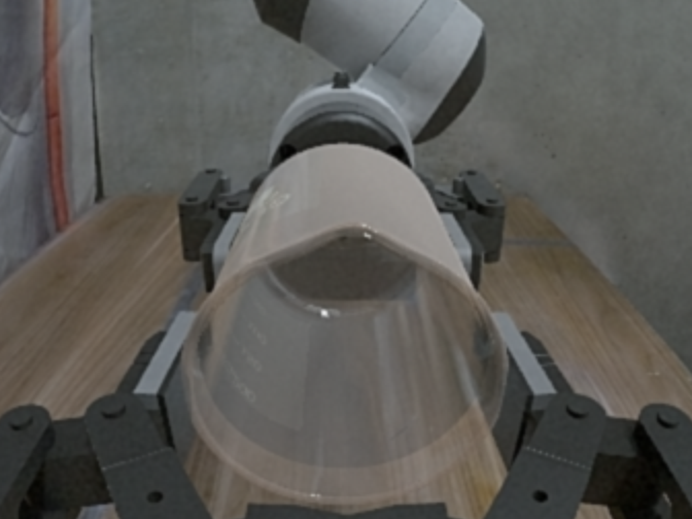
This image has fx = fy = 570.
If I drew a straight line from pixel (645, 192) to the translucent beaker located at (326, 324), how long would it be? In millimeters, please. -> 922 mm
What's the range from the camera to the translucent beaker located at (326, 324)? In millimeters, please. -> 210 mm
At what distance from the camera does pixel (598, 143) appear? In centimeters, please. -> 90.3 cm
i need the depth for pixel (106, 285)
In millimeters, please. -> 596 mm
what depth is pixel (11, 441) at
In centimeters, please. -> 8.7 cm
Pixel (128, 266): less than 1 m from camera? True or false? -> True
